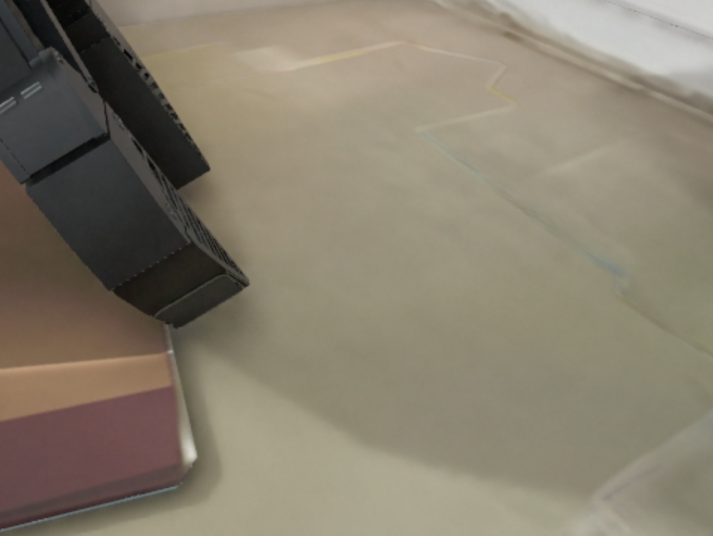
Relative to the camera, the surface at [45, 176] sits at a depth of 20.3 cm.
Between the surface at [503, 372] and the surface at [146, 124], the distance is 15.9 cm.
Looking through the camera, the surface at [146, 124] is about 31.1 cm away.
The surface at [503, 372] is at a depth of 26.1 cm.
